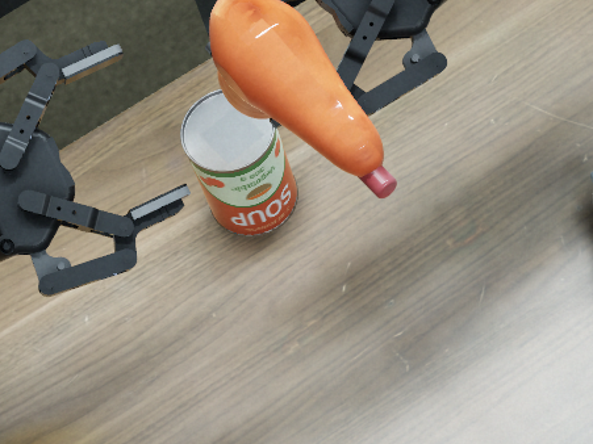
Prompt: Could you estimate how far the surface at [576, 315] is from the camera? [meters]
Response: Close to 1.29 m.

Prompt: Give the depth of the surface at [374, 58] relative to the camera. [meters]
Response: About 1.41 m.

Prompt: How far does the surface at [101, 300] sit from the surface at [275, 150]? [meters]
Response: The distance is about 0.18 m.

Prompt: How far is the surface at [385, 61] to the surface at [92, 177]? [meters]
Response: Estimated: 0.24 m.

